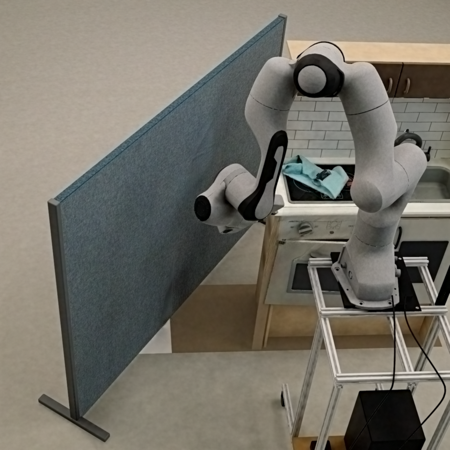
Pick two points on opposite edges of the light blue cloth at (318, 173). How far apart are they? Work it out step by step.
Real size: about 19.9 cm
Edge pixels: (291, 159), (343, 186)
Apparent size = sqrt((343 - 291)^2 + (186 - 159)^2) = 59 px
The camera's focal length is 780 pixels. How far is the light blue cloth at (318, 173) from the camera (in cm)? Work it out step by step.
Distance from the camera = focal length * real size / apparent size = 780 * 19.9 / 59 = 263.1 cm
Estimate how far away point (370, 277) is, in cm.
206.9
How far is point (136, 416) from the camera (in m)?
2.60
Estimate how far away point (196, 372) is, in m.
2.75
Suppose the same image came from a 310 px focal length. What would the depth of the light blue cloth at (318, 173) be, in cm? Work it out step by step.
Distance from the camera = focal length * real size / apparent size = 310 * 19.9 / 59 = 104.6 cm
